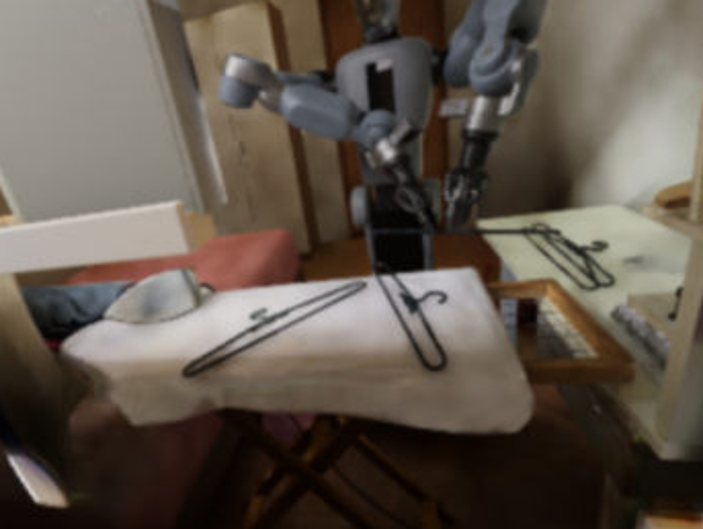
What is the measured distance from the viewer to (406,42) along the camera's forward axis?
3.430 feet

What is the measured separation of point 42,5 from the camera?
0.319 meters

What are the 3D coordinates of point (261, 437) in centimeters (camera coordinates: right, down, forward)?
(-20.6, 37.9, 79.0)

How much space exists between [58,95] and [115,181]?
0.099 meters

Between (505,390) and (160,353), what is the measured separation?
613 mm

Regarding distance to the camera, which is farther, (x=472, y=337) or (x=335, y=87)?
(x=335, y=87)

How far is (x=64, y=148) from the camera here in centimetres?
37.0

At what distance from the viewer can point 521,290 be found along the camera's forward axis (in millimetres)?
890

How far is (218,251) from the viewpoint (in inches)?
84.14

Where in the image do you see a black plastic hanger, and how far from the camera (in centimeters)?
(410, 302), 77.1 centimeters

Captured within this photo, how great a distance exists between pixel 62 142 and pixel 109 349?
0.545m

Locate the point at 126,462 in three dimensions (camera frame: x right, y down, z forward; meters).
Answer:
(-0.535, 0.467, 0.799)

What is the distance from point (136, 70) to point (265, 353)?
19.14 inches

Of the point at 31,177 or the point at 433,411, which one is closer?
the point at 31,177

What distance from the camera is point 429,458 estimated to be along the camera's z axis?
4.496 feet

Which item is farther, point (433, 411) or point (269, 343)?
point (269, 343)

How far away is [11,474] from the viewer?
2.584 ft

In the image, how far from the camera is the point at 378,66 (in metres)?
1.054
